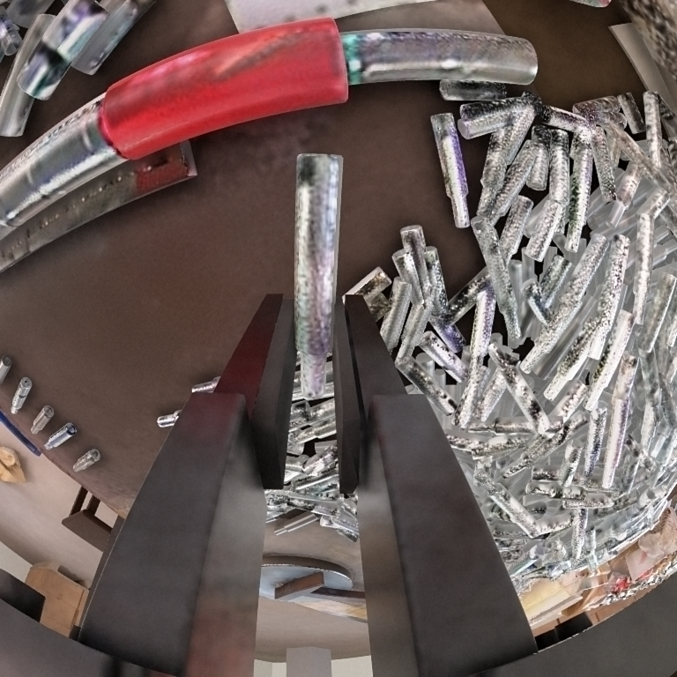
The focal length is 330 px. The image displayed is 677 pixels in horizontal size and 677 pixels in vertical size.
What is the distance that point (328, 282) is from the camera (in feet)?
0.22

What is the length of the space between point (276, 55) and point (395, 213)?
0.08m

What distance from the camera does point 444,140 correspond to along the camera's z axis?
10.5cm

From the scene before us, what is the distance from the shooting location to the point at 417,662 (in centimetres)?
1.3

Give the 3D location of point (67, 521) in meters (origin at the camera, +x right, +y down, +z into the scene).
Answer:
(-0.940, 0.635, 0.754)

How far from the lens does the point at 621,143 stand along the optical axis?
96 mm

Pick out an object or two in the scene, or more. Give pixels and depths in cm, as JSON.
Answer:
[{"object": "loose sleeve", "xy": [316, 276], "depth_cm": 6.4}, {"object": "small silvery cylinder", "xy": [648, 279], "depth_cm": 9.9}, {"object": "flat bar", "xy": [64, 219], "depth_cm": 10.5}]

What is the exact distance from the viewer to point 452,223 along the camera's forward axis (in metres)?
0.13

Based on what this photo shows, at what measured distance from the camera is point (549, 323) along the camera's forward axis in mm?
122

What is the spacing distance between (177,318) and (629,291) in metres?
0.23

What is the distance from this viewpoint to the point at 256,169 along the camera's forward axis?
0.12 meters

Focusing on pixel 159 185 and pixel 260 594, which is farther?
pixel 260 594

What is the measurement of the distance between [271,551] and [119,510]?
146 mm

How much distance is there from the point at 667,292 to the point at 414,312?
11.9 centimetres

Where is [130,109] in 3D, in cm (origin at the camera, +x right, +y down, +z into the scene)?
(-6.9, -7.5, 7.6)

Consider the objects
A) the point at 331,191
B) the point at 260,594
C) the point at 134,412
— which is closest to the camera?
the point at 331,191

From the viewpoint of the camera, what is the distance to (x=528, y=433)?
0.434 feet

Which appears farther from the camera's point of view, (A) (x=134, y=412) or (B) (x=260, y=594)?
(B) (x=260, y=594)
